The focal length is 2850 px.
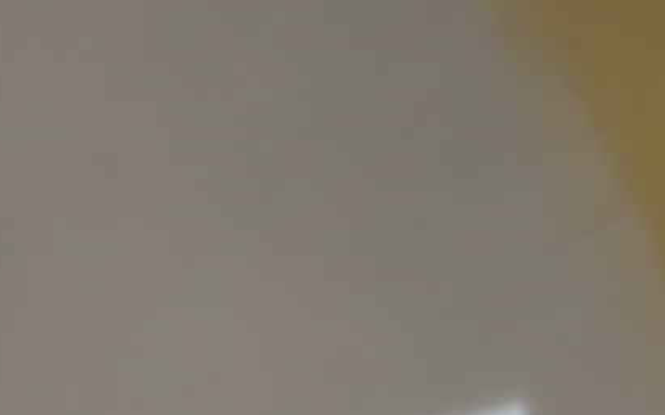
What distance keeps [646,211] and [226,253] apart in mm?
52

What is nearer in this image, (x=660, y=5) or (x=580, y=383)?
(x=580, y=383)

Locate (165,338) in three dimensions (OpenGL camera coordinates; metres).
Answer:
(-0.020, -0.016, -0.348)

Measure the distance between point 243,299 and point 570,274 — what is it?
0.040m

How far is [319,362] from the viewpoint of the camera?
1.128 feet

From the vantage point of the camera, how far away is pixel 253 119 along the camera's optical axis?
14.25 inches

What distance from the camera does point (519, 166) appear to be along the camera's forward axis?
35.3 centimetres

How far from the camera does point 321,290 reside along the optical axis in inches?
13.73

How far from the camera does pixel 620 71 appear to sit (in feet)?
1.175

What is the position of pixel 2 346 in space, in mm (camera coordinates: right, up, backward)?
(-41, -17, -351)

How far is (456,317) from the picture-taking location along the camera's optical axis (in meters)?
0.344

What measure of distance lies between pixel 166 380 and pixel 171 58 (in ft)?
0.151

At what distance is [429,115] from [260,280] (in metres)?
0.031

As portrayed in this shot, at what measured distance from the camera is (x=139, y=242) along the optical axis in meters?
0.355

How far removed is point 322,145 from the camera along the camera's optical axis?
0.359 meters

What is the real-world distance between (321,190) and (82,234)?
3.0 cm

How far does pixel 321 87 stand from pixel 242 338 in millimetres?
36

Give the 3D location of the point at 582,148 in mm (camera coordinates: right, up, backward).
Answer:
(31, 7, -353)

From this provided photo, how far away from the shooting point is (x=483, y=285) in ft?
1.135

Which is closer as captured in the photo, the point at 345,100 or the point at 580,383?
the point at 580,383
